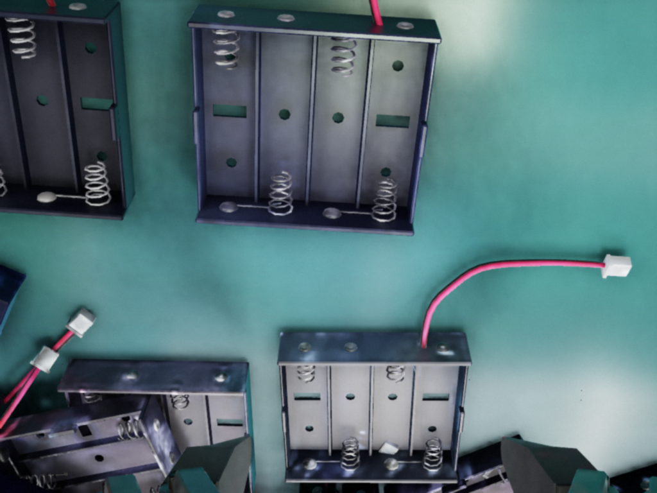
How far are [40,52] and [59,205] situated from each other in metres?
0.04

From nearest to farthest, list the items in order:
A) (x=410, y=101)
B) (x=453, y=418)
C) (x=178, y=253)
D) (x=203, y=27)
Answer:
(x=203, y=27)
(x=410, y=101)
(x=178, y=253)
(x=453, y=418)

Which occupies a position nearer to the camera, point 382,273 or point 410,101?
point 410,101

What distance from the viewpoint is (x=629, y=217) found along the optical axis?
0.762 ft

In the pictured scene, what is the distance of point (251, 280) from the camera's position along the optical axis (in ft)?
0.81

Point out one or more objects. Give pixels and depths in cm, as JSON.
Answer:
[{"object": "black battery holder", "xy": [335, 189], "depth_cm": 22.7}]

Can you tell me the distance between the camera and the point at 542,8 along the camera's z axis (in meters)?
0.20

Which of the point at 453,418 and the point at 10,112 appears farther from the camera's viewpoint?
the point at 453,418

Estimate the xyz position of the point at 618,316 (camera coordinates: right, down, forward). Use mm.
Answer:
(96, 23, 253)

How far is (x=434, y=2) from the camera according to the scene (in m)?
0.20

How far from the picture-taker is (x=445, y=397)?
0.899ft

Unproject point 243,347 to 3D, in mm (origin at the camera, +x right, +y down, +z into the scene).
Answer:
(-29, 35, 263)

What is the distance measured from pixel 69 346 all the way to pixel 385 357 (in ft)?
0.36

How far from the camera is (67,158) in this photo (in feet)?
0.73

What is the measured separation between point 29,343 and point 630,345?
0.21m

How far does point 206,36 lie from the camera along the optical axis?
20.2 cm

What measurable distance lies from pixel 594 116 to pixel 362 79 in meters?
0.07

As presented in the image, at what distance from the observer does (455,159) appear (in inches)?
8.76
